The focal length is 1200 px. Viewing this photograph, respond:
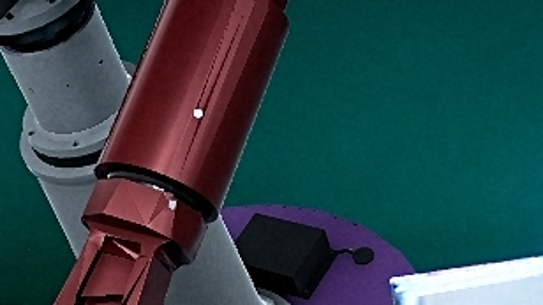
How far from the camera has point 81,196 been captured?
117.2 cm

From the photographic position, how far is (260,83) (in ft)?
2.20

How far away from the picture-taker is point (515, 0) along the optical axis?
234.1 cm

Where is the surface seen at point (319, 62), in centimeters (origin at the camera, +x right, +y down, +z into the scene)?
(9.2, -17.3, 236.4)

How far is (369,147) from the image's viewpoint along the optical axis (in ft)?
7.06

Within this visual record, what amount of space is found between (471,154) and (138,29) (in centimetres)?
87.6

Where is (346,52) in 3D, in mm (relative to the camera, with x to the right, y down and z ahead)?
(142, -193, 2366)

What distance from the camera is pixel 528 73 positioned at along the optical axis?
2.18 metres

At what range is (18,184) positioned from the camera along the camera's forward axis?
2338 mm

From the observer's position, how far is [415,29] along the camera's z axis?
7.745 feet

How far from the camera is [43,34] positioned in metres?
1.06

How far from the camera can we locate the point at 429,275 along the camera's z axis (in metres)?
0.90

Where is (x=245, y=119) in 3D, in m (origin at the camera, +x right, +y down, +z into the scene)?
(-0.014, -0.018, 0.662)
